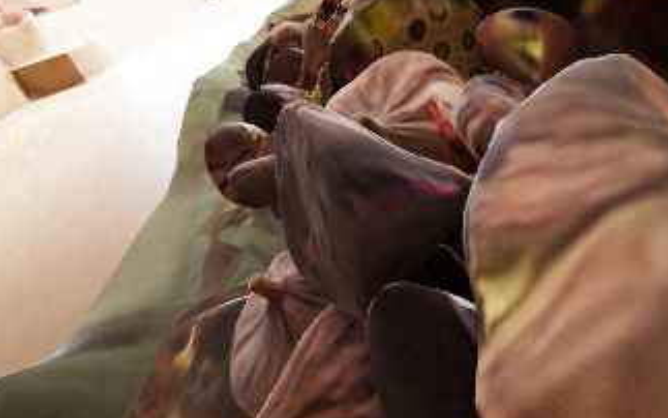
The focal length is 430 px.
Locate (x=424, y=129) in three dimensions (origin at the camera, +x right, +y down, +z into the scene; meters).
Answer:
(0.044, -0.035, 0.197)

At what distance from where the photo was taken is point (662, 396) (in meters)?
0.055

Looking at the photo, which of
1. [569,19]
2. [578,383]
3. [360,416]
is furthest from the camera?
[569,19]

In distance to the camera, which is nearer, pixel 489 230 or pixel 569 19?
pixel 489 230

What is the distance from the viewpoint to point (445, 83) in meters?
0.216

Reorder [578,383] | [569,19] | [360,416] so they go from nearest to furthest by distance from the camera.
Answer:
[578,383] < [360,416] < [569,19]

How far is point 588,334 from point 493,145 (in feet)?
0.223

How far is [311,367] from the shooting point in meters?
0.179

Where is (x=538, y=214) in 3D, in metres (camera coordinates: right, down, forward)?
(0.049, 0.001, 0.093)

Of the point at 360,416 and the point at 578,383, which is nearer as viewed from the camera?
the point at 578,383

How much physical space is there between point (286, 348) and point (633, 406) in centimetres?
24.0

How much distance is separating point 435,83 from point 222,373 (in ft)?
0.899

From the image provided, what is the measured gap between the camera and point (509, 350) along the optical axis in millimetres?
85

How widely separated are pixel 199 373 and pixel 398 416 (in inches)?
10.98

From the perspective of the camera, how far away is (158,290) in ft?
1.718

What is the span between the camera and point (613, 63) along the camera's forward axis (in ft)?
0.335

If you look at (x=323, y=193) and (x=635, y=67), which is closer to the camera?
(x=635, y=67)

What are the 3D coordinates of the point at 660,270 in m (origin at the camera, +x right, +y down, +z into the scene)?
(0.060, 0.011, 0.065)

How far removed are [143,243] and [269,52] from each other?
0.339 meters

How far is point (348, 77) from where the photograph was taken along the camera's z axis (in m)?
0.274

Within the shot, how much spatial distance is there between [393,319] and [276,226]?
0.401 m

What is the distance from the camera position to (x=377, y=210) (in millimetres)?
131

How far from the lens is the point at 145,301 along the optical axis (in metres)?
0.517
